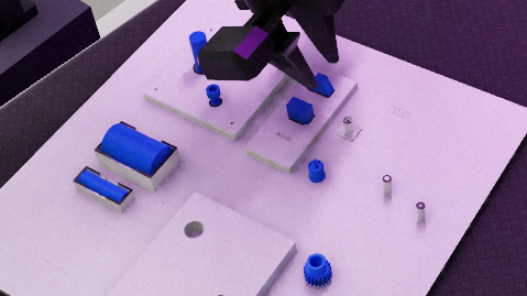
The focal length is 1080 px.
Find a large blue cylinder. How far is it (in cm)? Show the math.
Pixel: (143, 154)
Endpoints: (104, 135), (161, 162)
Span in pixels = sqrt((161 - 104)^2 + (162 - 135)^2) = 63 px
Physical span: about 5.9 cm
Depth = focal length * physical span / span in pixels = 1080 * 5.9 / 63 = 101.1 cm
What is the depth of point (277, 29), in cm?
91.7
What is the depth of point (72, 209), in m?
0.95
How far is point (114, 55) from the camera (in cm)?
109.0
